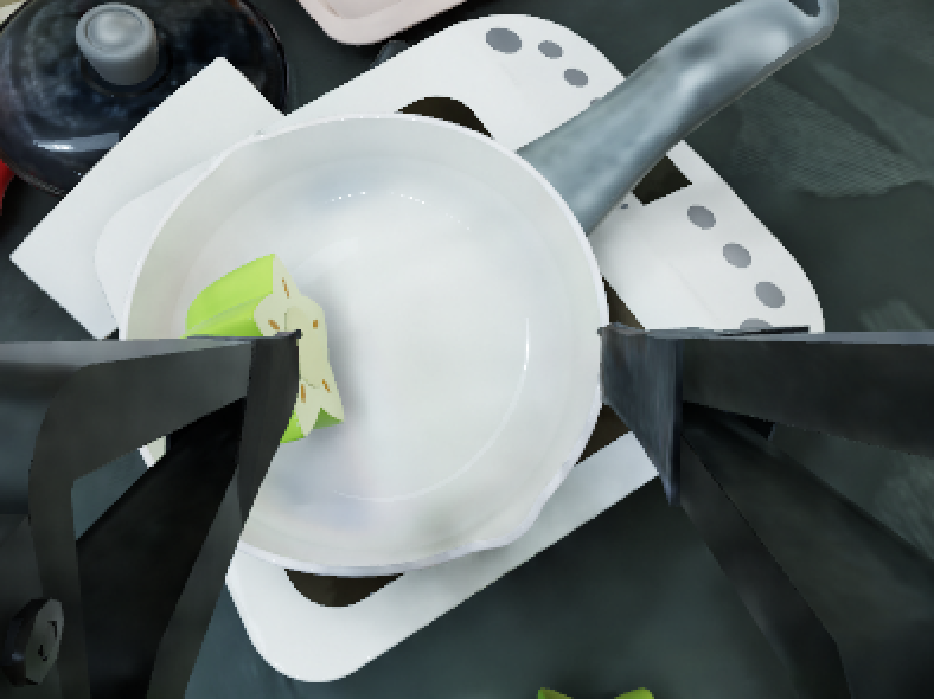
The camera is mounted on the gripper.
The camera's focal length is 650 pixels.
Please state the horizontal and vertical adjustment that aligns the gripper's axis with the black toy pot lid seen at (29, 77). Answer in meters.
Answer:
left 0.144 m, then up 0.045 m
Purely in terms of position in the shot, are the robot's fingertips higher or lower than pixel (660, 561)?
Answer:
higher
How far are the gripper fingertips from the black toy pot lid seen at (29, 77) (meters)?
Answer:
0.206 m
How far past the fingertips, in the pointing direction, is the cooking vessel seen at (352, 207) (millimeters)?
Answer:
79 mm
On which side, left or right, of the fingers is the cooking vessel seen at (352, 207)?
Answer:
left
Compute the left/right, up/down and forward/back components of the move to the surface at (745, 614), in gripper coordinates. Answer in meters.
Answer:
right 0.086 m, then down 0.093 m, then forward 0.027 m
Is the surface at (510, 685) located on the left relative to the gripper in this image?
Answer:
nope
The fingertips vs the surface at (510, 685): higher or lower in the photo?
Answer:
higher
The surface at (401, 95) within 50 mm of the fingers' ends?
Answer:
nope
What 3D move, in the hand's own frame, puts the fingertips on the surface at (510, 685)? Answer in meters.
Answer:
right 0.022 m, then down 0.111 m, then forward 0.020 m
